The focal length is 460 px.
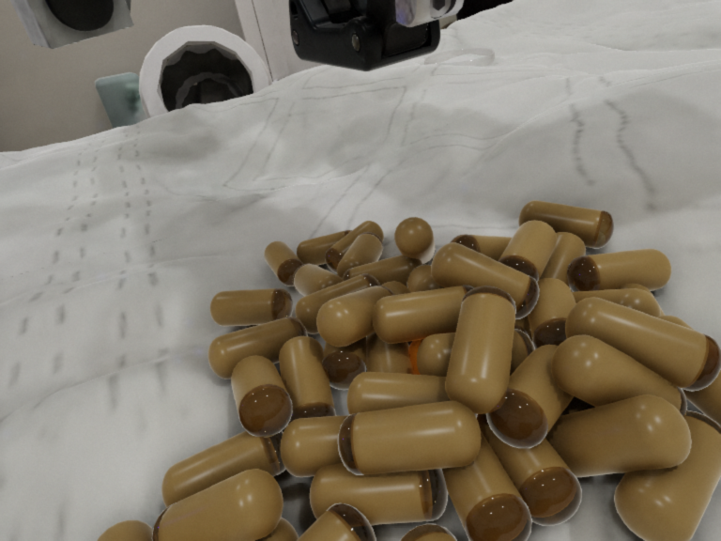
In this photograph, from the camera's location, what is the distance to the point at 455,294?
0.349 feet

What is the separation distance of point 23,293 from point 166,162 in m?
0.184

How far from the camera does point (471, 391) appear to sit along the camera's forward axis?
82 millimetres

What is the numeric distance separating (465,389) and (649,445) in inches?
1.16

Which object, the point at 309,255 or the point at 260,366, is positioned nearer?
the point at 260,366

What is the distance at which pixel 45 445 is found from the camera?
0.365 feet

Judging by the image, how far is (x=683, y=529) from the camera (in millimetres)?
70

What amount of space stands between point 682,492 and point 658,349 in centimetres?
2.4

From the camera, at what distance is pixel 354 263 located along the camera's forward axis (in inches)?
6.04

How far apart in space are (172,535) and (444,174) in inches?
7.60

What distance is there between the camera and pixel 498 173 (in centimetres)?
19.0

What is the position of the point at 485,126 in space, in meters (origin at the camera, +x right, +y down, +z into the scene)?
(0.074, -0.085, 0.271)

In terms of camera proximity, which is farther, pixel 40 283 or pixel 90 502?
pixel 40 283

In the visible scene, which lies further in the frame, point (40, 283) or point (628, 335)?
point (40, 283)

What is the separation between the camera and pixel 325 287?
0.142 m

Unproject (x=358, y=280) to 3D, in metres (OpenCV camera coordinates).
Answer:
(-0.001, 0.003, 0.135)

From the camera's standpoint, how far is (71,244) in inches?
8.94
